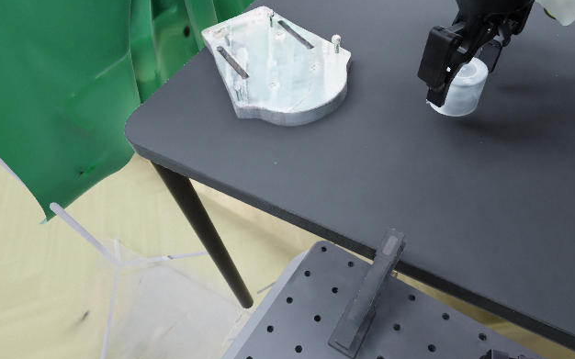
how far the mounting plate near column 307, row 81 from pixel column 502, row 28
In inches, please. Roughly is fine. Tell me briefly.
Around 9 inches.

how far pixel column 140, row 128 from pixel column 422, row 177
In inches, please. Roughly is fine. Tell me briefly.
Around 15 inches.

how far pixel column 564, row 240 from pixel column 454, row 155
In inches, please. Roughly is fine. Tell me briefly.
Around 5 inches.

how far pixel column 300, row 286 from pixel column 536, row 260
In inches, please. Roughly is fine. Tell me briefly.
Around 9 inches.

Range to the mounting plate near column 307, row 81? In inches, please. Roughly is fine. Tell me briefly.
It's about 20 inches away.

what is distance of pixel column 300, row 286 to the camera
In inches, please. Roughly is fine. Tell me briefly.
Pixel column 300, row 286 sits about 14 inches away.

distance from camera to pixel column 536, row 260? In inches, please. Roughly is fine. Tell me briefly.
14 inches or so.

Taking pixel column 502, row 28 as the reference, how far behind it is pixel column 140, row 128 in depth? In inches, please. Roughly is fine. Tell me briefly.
Close to 5 inches.

